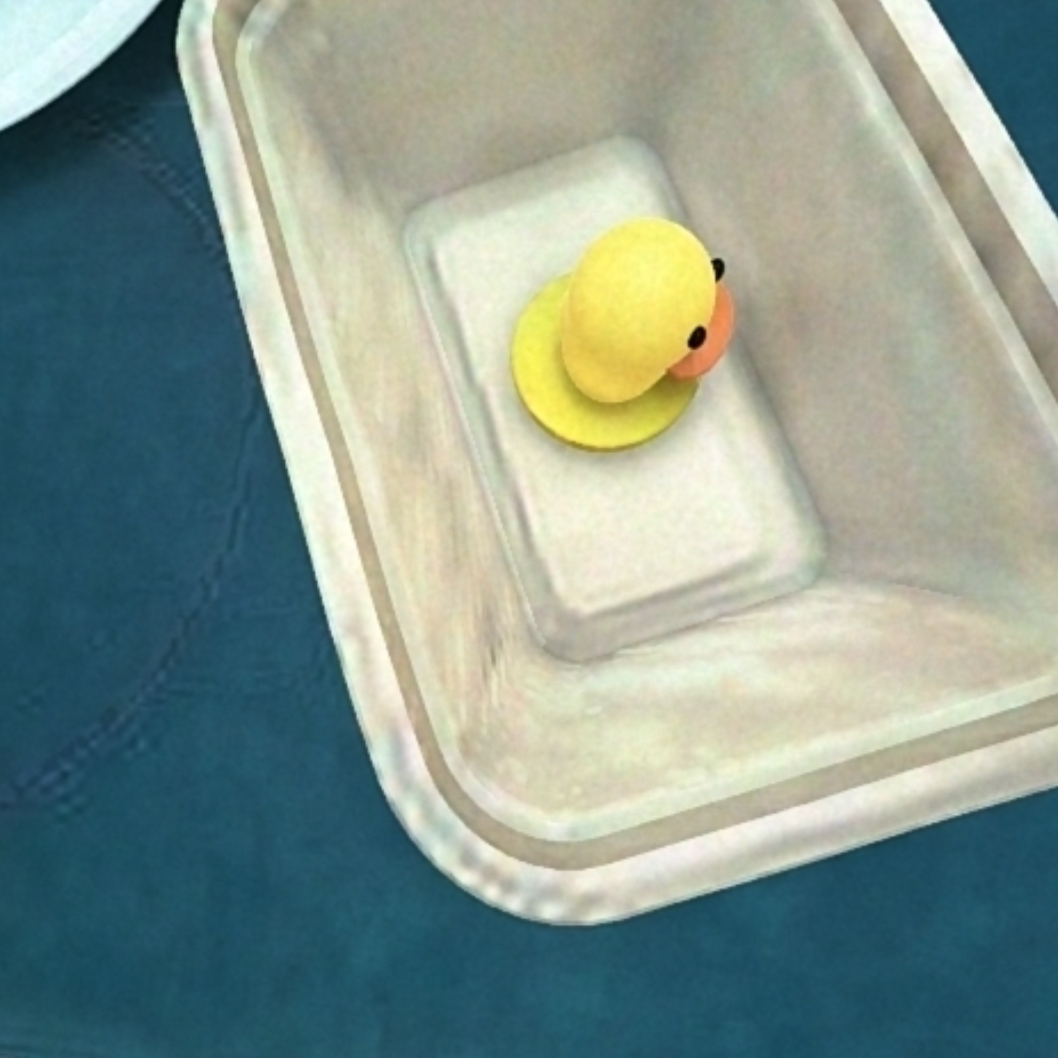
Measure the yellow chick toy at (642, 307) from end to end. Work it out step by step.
Physical size ≈ 3.6 cm
Edges: (560, 324), (726, 290)
Size in pixels = sqrt((726 - 560)^2 + (324 - 290)^2) = 169 px
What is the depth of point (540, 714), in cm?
9.7
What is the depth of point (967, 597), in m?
0.09
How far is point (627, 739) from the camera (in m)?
0.09
